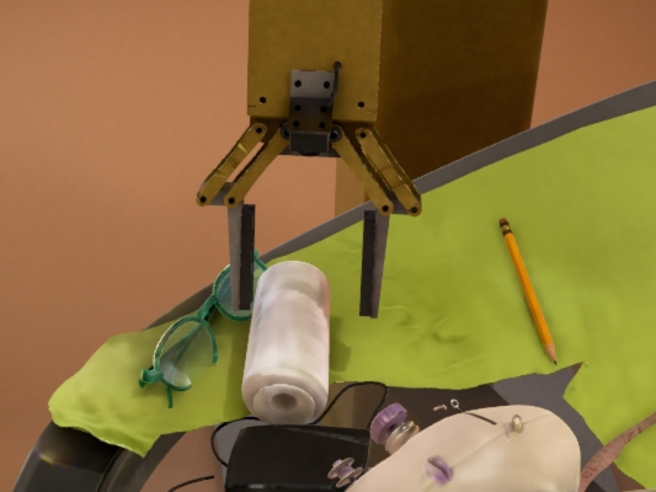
distance the measuring tape located at (601, 461) to the yellow pencil located at (510, 239) - 21 centimetres
sensor-to-white thread spool located at (303, 321) distance - 113 centimetres
Distance (pixel (303, 162), the white thread spool located at (303, 321)) - 128 centimetres
